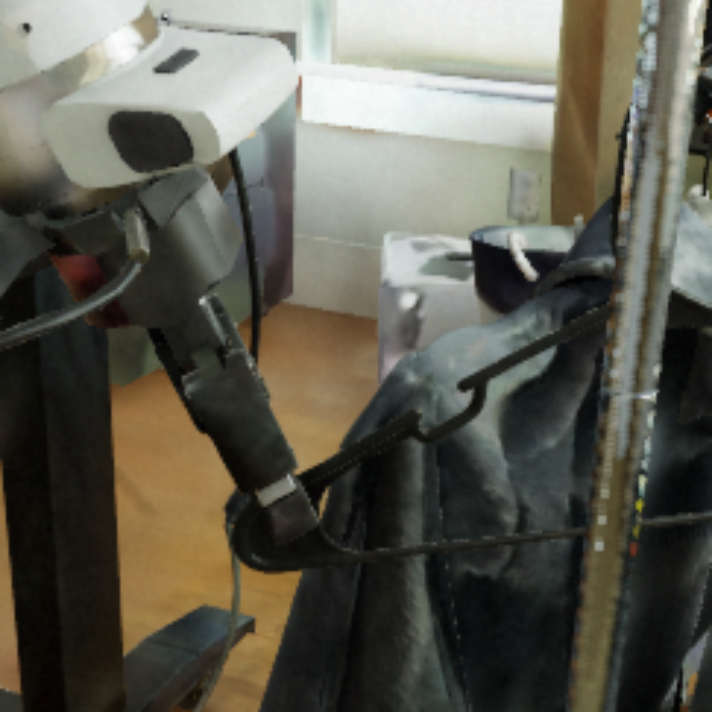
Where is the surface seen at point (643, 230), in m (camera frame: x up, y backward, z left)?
(0.052, -0.532, -0.120)

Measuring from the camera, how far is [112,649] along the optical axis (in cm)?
127.8

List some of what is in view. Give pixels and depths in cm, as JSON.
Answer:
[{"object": "clothes rack", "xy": [616, 523], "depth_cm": 57.8}]

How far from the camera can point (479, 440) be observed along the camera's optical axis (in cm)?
70.3

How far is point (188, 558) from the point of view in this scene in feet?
6.360

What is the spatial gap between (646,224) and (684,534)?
333 millimetres

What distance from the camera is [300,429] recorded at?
2436mm

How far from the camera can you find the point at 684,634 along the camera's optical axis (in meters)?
0.834

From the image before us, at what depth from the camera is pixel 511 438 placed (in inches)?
27.94

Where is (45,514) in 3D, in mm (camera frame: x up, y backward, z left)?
(-141, -1150, 274)

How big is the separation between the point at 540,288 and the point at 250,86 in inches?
11.54

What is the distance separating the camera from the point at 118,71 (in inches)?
19.04

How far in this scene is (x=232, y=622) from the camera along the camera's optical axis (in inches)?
55.09
